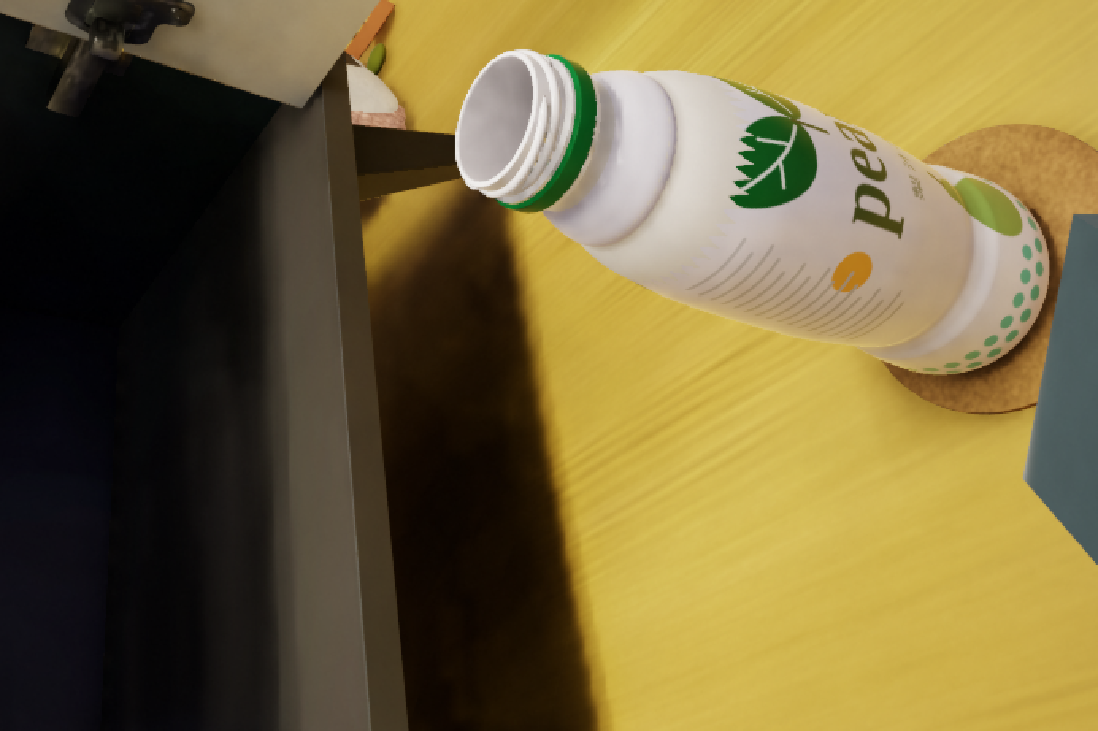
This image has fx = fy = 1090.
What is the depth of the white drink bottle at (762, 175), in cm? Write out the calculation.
Real span: about 6.2 cm
Endpoints: (714, 313), (790, 99)
Span in the image = sqrt((790 - 714)^2 + (313 - 99)^2) = 227 px
Distance = focal length * real span / span in the image = 1090 * 6.2 / 227 = 29.8 cm
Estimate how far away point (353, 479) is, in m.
0.442
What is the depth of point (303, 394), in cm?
49.5
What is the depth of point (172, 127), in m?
0.598
